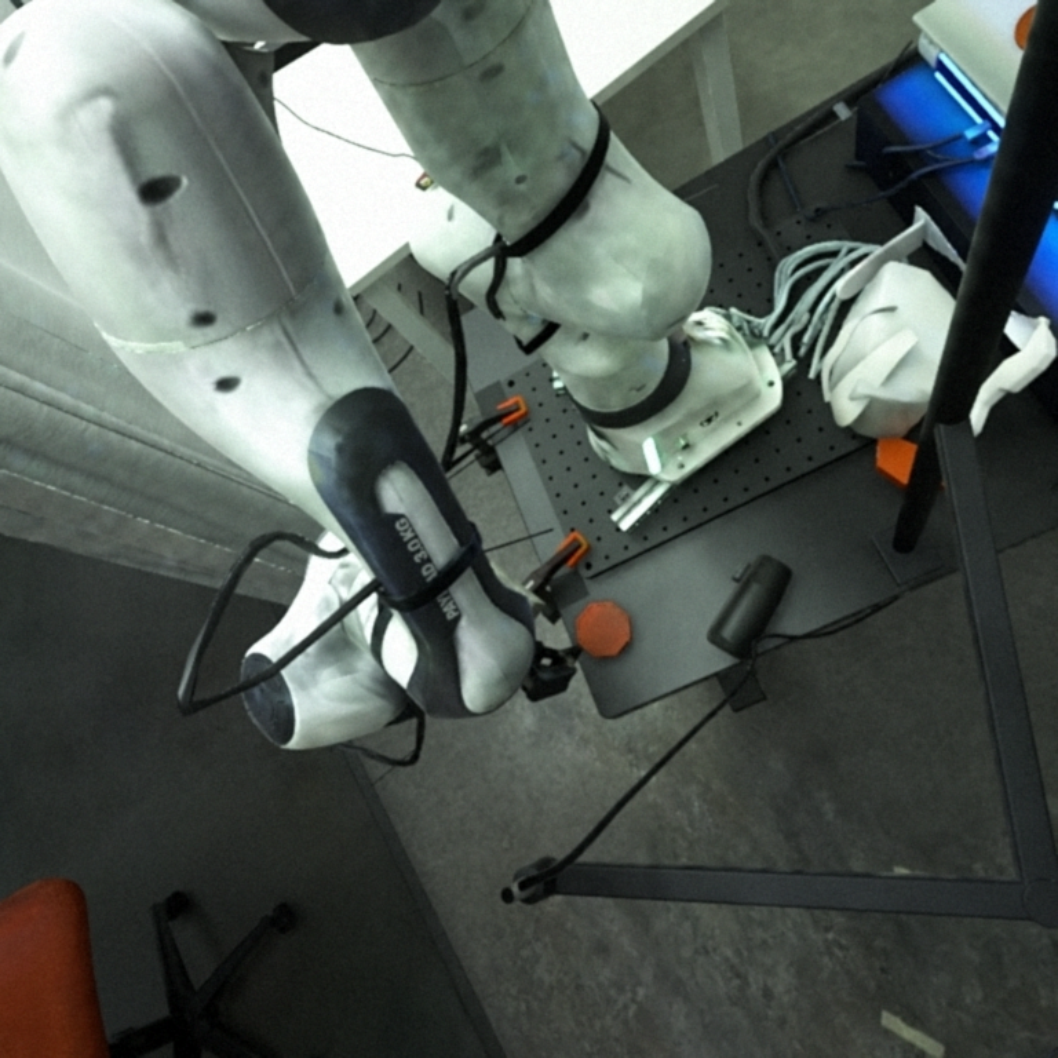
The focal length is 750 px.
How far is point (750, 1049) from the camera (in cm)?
141.0
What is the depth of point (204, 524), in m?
1.046
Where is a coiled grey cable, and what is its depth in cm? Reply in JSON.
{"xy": [802, 313], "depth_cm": 84.7}
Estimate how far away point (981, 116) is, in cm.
76.7
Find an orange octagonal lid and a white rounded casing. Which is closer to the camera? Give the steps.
Orange octagonal lid: pixel (597, 638), depth ≈ 87.4 cm
White rounded casing: pixel (885, 394), depth ≈ 72.7 cm
Comparison: 72.7 < 87.4
Closer to the camera: white rounded casing
